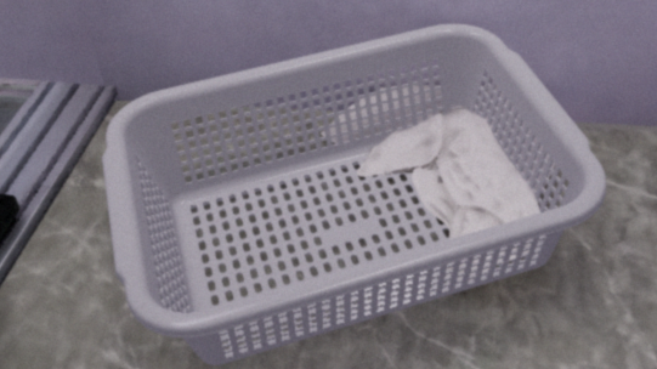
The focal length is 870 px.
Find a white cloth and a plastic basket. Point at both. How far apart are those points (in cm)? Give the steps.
White cloth: at (447, 175), depth ≈ 77.1 cm
Plastic basket: at (156, 191), depth ≈ 75.2 cm
Difference across the image ≈ 25.3 cm
Depth difference = 77.1 - 75.2 = 1.9 cm
Distance = sqrt(difference across the image^2 + depth difference^2) = sqrt(25.3^2 + 1.9^2) = 25.4 cm
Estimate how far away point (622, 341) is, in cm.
66.0
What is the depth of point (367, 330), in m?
0.681
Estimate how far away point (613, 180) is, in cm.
79.5
